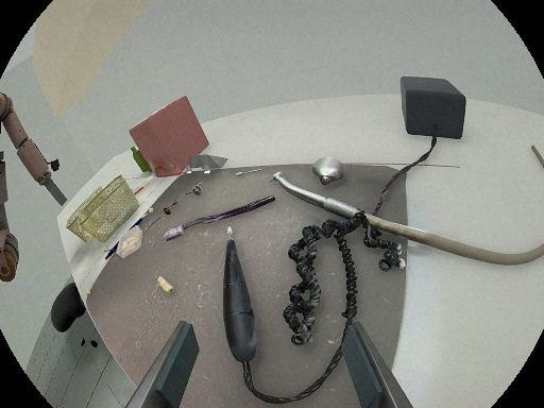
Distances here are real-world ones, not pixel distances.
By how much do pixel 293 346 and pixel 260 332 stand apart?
0.035 m

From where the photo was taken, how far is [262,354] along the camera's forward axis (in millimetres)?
150

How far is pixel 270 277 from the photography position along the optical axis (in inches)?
8.22

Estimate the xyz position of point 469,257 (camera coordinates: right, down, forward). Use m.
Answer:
(0.197, 0.054, 0.134)

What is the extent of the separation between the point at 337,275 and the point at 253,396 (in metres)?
0.140

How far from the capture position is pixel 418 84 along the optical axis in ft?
0.887

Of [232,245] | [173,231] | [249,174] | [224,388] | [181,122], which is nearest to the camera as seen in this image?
[224,388]

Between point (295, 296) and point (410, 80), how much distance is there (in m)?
0.440

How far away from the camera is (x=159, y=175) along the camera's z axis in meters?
0.538

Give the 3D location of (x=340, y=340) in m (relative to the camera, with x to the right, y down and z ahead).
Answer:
(0.057, 0.114, 0.140)

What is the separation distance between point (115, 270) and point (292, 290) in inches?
13.57

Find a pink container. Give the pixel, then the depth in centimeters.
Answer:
(170, 128), 45.1 centimeters

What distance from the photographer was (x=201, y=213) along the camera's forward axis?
336 mm

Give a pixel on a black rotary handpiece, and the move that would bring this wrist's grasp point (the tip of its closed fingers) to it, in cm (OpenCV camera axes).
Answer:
[236, 284], offset (-3.3, 0.7, 9.9)

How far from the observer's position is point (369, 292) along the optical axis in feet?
0.531

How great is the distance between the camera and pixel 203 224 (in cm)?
31.1

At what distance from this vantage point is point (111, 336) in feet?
0.633

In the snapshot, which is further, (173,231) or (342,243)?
(173,231)

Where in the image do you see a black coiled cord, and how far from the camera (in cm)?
(392, 255), 16.6 cm

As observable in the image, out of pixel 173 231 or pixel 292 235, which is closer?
pixel 292 235

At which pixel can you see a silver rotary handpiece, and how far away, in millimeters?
(319, 202), 250 millimeters

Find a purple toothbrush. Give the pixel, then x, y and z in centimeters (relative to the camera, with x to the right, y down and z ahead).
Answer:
(180,230), at (-14.6, 4.1, 30.3)
